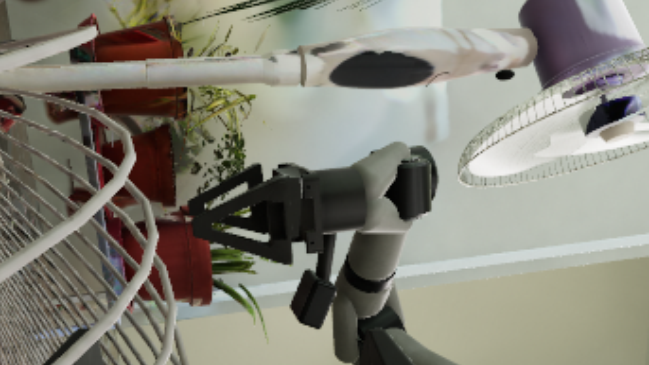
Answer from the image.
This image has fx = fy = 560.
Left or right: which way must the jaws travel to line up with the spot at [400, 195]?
right
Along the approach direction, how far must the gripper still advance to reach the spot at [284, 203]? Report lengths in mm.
268 millimetres
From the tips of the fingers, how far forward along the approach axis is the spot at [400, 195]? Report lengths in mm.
341 millimetres
